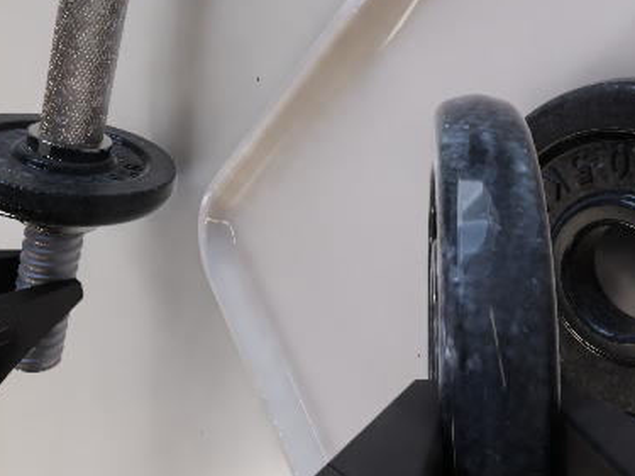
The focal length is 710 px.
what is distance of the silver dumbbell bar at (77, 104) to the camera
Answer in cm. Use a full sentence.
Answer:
From the lens, the silver dumbbell bar at (77, 104) is about 30.5 centimeters away.
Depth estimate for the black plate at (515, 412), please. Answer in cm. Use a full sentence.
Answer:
The z-distance from the camera to the black plate at (515, 412) is 8.5 centimeters.
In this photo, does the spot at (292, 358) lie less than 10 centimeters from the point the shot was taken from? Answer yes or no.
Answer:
No
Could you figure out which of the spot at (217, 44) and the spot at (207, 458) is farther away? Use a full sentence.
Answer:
Of the spot at (217, 44) and the spot at (207, 458), the more distant from the viewpoint is the spot at (207, 458).
